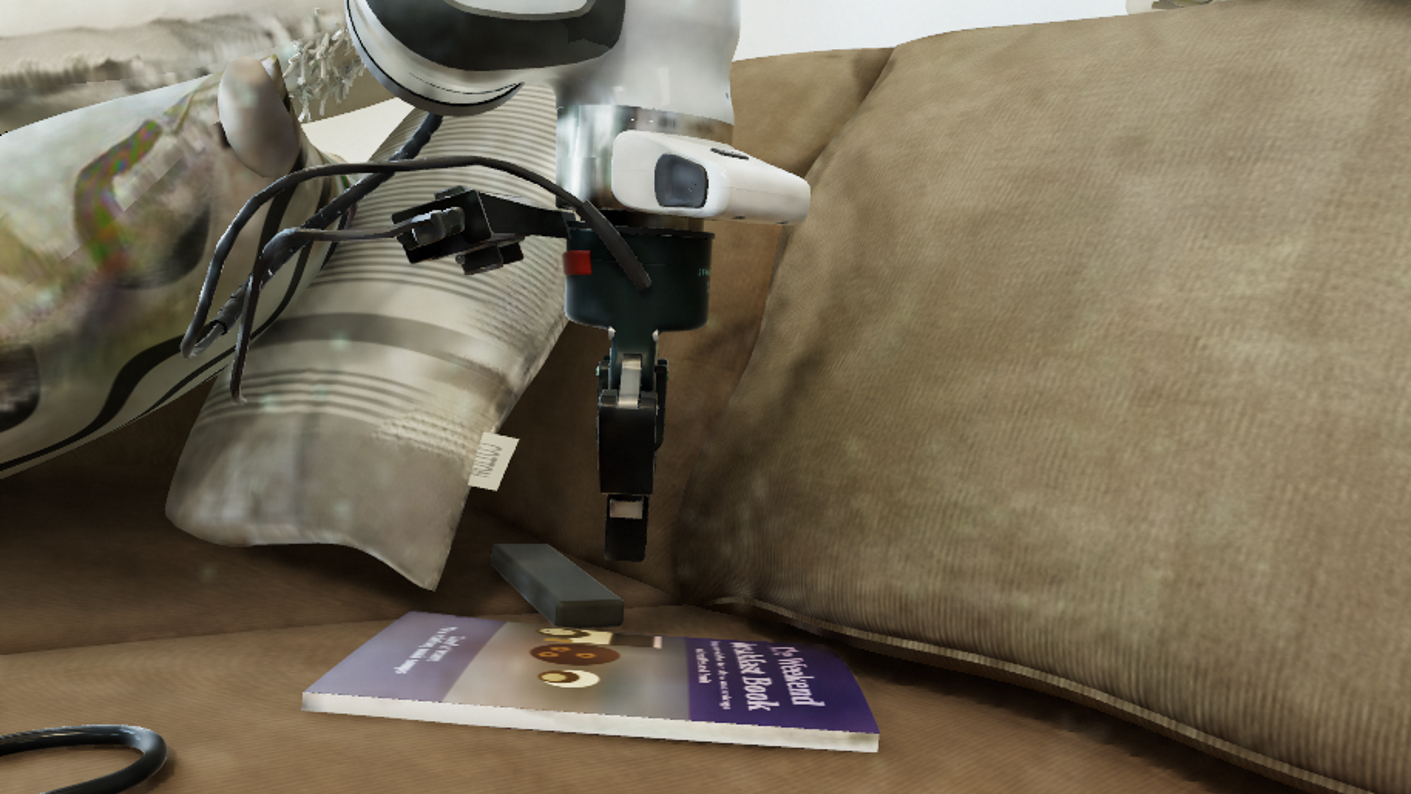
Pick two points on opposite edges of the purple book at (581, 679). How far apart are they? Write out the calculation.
Physical size ≈ 22.9 cm
Opposite edges: (343, 659), (867, 703)
Size in the image = √((867 − 343)² + (703 − 659)²) = 526 px
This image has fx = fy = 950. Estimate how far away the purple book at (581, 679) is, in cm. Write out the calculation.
Depth = focal length × physical size ÷ size in the image = 950 × 22.9 ÷ 526 = 41.4 cm
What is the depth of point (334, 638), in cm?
48.1
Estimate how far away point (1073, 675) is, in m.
0.402
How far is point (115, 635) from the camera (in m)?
0.480
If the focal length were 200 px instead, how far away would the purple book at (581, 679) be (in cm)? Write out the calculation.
Depth = focal length × physical size ÷ size in the image = 200 × 22.9 ÷ 526 = 8.7 cm
